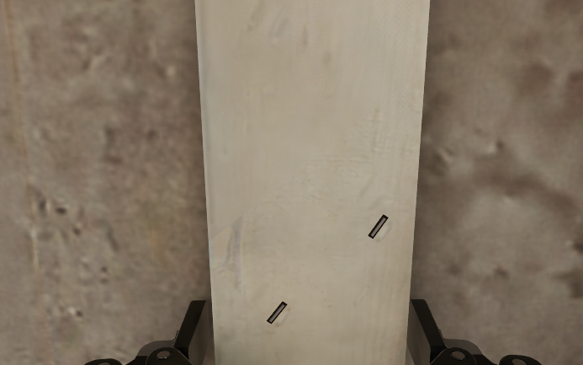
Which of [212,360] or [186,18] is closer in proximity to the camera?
[186,18]

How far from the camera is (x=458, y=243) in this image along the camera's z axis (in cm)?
20.8

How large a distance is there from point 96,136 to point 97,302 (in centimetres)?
8.0

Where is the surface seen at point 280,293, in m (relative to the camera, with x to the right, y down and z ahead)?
(-0.004, 0.042, 0.177)

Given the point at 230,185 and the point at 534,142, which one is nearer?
the point at 230,185

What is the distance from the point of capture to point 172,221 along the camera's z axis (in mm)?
209

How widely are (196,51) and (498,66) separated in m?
0.122

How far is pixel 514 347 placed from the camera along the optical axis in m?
0.222

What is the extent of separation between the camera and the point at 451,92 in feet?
0.623

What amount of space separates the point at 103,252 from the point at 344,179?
4.73 inches

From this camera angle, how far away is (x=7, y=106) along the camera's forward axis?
0.197 meters

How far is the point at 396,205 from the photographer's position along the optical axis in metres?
0.167

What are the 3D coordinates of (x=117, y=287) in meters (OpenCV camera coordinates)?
(-0.081, 0.049, 0.219)

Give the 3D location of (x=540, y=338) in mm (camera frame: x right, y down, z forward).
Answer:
(119, 74, 220)

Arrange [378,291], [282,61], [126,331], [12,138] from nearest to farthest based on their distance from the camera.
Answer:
1. [282,61]
2. [378,291]
3. [12,138]
4. [126,331]

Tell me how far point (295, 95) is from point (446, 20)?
0.073m

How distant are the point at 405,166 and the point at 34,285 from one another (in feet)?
0.583

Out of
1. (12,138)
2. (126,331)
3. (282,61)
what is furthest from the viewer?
(126,331)

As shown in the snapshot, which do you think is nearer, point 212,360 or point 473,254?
point 473,254

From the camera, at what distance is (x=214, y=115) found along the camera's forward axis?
16.0 cm

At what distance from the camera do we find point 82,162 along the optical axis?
0.203m

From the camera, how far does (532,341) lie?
0.220 metres

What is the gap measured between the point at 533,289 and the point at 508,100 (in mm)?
89
